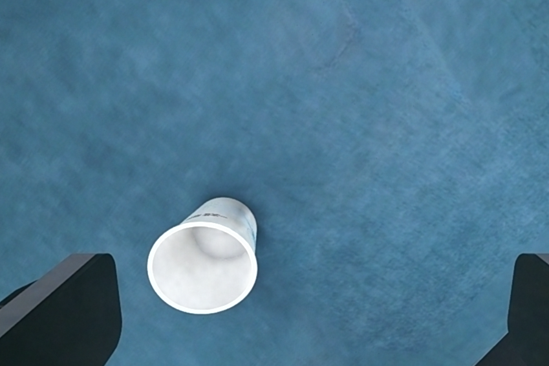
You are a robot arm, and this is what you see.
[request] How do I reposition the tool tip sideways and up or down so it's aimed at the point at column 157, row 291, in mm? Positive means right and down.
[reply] [-104, 100]
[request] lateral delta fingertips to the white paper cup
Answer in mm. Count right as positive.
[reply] -81
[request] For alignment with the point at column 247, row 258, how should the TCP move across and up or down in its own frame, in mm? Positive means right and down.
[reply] [-49, 101]
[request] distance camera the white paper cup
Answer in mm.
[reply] 363
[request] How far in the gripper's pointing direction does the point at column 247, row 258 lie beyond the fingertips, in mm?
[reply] 227
